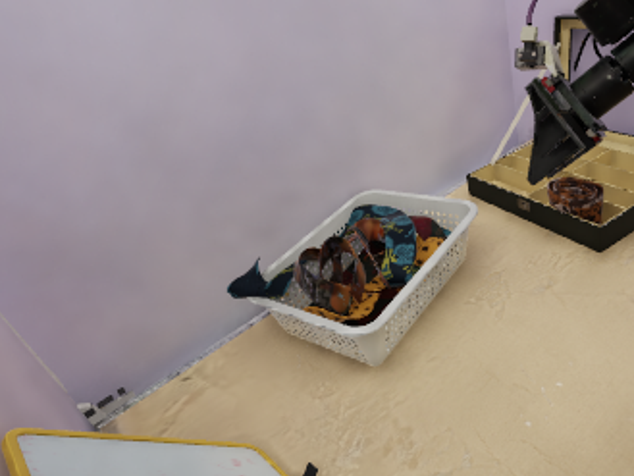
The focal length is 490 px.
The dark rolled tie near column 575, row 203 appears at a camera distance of 76.0 centimeters.
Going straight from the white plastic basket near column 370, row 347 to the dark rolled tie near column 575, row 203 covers 42.2 centimeters.
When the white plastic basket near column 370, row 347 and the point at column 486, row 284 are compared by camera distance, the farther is the point at column 486, row 284.
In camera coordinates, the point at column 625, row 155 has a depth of 89.8 centimeters.
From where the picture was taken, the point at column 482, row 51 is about 105.4 centimeters away.
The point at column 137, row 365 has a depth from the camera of 83.6 centimeters.
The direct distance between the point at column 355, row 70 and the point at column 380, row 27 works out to 9.5 centimeters.
